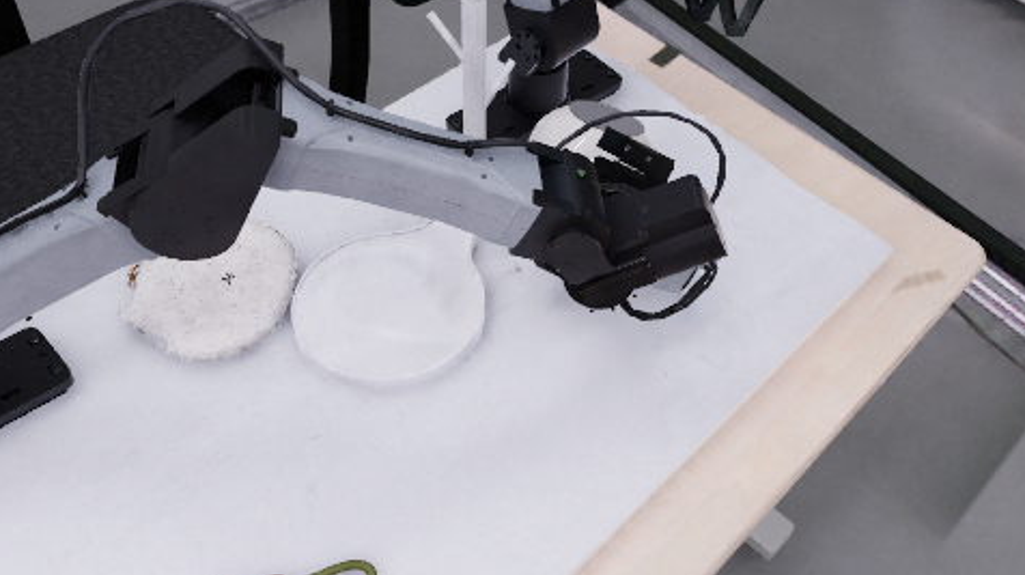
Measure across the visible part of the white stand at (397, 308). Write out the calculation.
True size: about 16.9 cm
Endpoints: (295, 333), (484, 288)
Apparent size = sqrt((484 - 295)^2 + (333 - 288)^2) = 194 px
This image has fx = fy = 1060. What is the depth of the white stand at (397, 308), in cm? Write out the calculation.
Depth = focal length * true size / apparent size = 1060 * 16.9 / 194 = 92.3 cm
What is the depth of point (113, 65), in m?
1.395
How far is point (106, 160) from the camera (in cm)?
68.8
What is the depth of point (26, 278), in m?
0.697
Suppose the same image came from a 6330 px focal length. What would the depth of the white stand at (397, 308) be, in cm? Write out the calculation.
Depth = focal length * true size / apparent size = 6330 * 16.9 / 194 = 551.4 cm
